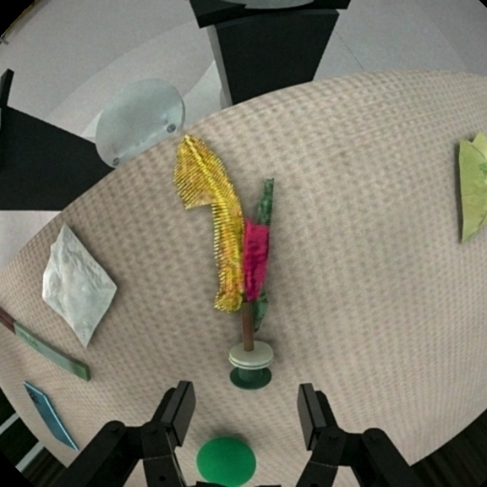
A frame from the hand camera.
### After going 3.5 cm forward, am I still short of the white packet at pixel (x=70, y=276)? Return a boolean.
true

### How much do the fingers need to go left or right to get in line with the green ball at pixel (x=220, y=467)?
2.8 cm left

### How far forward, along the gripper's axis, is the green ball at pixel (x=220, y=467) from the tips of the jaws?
1.1 cm

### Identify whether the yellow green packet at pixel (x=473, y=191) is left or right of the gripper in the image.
right

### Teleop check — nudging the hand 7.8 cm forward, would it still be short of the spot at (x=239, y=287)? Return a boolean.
false

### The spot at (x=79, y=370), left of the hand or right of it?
left

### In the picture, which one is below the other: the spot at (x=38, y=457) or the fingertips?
the spot at (x=38, y=457)

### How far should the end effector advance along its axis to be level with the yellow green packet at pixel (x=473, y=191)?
4.5 cm

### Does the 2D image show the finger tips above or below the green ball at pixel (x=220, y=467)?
above

